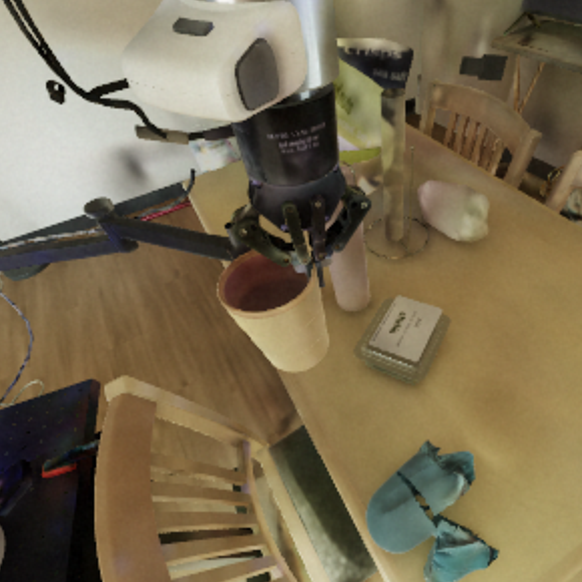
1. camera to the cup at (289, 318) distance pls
around 0.325m
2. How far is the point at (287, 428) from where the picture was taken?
around 1.232m
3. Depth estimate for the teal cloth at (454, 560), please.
around 0.242m
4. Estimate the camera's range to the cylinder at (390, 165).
around 0.623m
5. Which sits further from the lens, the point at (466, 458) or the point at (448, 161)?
the point at (448, 161)
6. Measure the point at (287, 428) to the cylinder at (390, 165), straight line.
around 1.036m
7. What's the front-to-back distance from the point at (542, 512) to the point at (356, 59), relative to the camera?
around 0.497m
